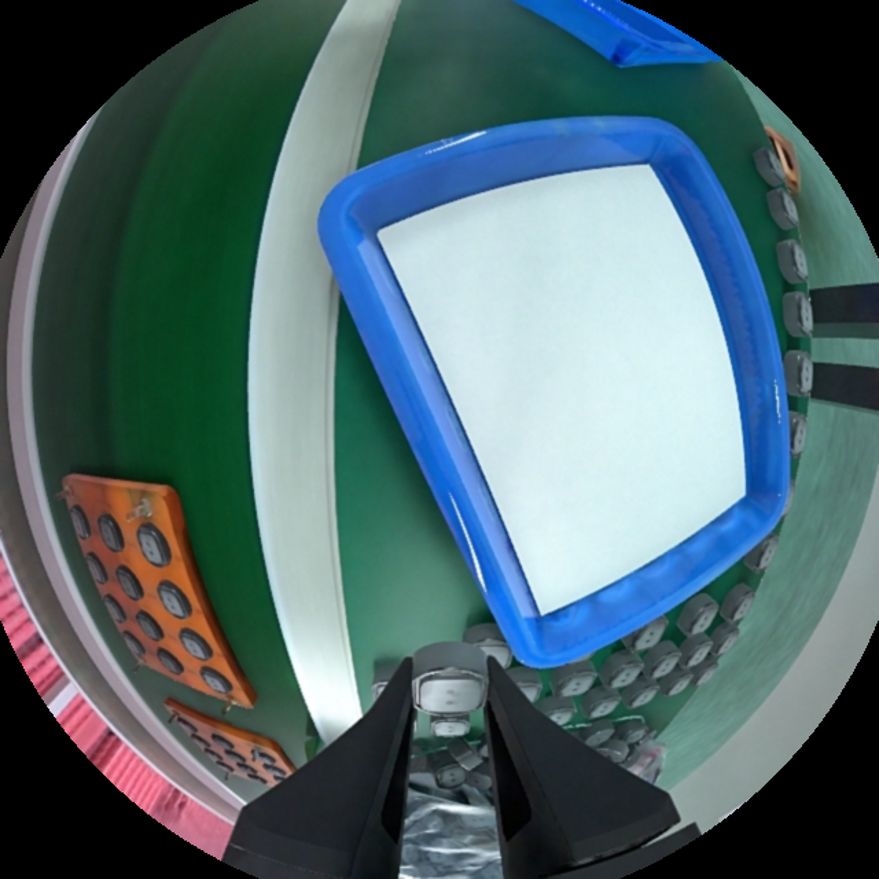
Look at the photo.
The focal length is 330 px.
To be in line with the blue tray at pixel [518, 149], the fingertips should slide 1.0 inches to the right.
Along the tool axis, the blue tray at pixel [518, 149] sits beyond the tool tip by 1.0 inches.
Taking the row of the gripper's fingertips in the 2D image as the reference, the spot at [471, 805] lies below it.
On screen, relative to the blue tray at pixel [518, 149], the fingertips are lower.
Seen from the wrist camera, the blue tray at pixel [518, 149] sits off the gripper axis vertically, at 7.1 inches up.
